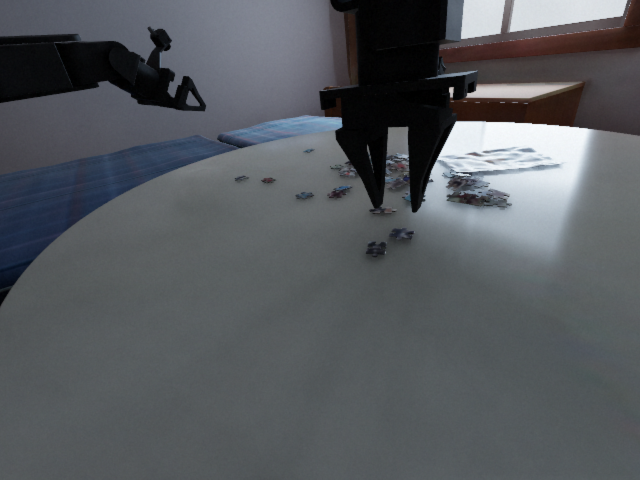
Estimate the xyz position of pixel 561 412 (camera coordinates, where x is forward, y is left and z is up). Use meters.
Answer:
(0.136, -0.104, -0.075)

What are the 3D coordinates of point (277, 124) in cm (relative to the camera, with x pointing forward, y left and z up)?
(185.5, 25.3, 68.9)

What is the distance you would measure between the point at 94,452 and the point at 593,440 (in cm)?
21.3

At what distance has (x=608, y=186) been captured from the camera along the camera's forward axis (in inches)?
12.78

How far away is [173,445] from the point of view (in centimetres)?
14.0

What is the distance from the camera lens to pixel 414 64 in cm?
20.3

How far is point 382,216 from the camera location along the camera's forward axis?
320 millimetres

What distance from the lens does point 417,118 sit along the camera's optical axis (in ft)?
0.677

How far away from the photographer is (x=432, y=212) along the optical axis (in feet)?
1.037

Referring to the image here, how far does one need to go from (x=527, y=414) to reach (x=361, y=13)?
0.234 meters

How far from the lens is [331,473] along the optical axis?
12.4 centimetres

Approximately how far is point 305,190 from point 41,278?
28.9cm

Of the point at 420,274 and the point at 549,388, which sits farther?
the point at 420,274

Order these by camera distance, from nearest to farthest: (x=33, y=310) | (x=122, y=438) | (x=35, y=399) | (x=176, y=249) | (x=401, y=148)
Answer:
(x=122, y=438) → (x=35, y=399) → (x=33, y=310) → (x=176, y=249) → (x=401, y=148)

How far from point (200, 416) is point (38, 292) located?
219mm

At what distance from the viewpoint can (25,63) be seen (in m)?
0.439

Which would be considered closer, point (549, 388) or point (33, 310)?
point (549, 388)
